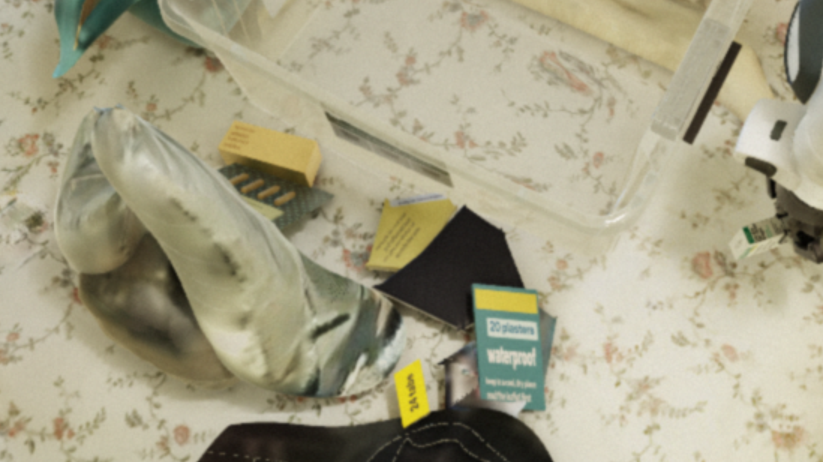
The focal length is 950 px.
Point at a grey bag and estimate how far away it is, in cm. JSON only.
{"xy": [132, 189], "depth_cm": 83.6}
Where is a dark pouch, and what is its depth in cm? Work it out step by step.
Pixel: (450, 260)
Opposite edges: (420, 311), (505, 236)
Span in pixels = sqrt((505 - 420)^2 + (311 - 236)^2) = 113 px
Physical span: about 13.5 cm
Depth = focal length * physical span / span in pixels = 950 * 13.5 / 113 = 113.5 cm
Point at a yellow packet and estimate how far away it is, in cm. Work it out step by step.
Pixel: (415, 222)
Opposite edges: (365, 267), (432, 193)
Span in pixels = sqrt((432 - 365)^2 + (267 - 193)^2) = 100 px
Physical span: about 12.3 cm
Depth = focal length * physical span / span in pixels = 950 * 12.3 / 100 = 116.8 cm
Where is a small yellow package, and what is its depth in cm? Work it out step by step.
Pixel: (300, 167)
Opposite edges: (223, 139), (319, 165)
Span in pixels = sqrt((319 - 223)^2 + (165 - 139)^2) = 99 px
Physical span: about 11.9 cm
Depth = focal length * physical span / span in pixels = 950 * 11.9 / 99 = 114.2 cm
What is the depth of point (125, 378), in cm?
109.4
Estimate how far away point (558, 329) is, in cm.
111.6
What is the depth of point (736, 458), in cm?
105.4
